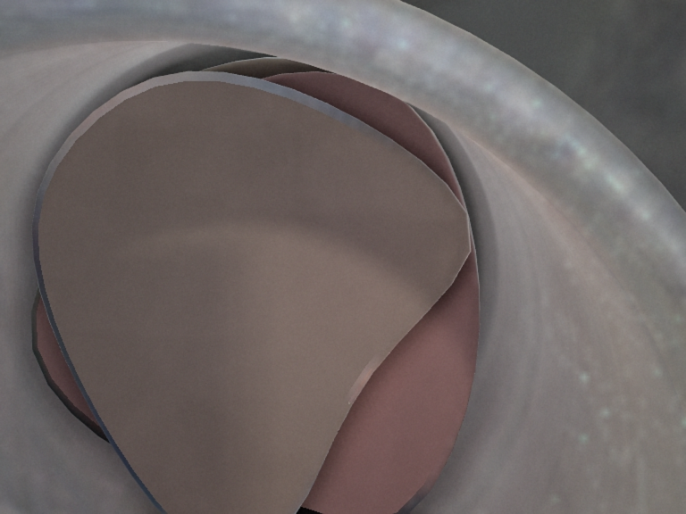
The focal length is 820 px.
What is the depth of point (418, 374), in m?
0.107
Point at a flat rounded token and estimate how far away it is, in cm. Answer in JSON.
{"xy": [232, 304], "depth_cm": 10.8}
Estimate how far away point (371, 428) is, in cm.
10.9
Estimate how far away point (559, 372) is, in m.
0.089
